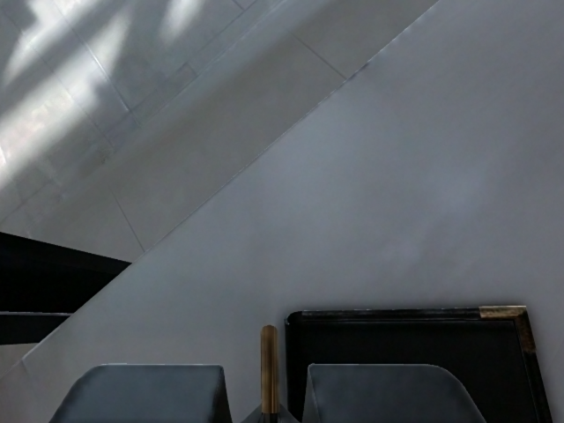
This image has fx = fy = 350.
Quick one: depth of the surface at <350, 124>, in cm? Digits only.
30.0

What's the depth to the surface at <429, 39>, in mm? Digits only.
302

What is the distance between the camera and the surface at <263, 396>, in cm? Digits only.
11.1

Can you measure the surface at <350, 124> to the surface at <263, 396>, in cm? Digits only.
23.9

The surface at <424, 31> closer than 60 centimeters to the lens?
yes

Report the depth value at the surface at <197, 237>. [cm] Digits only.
31.0

